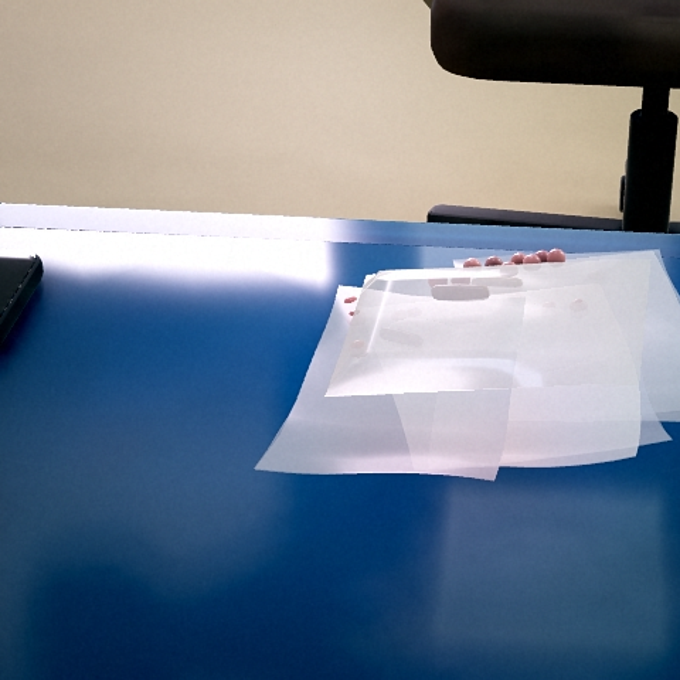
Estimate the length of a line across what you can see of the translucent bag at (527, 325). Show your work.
Physical span: about 9.0 cm
Edges: (347, 331), (645, 322)
Apparent span = sqrt((645 - 347)^2 + (331 - 322)^2) = 298 px
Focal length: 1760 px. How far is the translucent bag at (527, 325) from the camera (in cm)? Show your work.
Distance = focal length * physical span / apparent span = 1760 * 9.0 / 298 = 53.2 cm
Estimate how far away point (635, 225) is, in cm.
200.6
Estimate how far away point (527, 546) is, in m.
0.468
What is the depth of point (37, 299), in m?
0.581
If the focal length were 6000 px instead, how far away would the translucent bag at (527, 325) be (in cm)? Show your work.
Distance = focal length * physical span / apparent span = 6000 * 9.0 / 298 = 181.2 cm
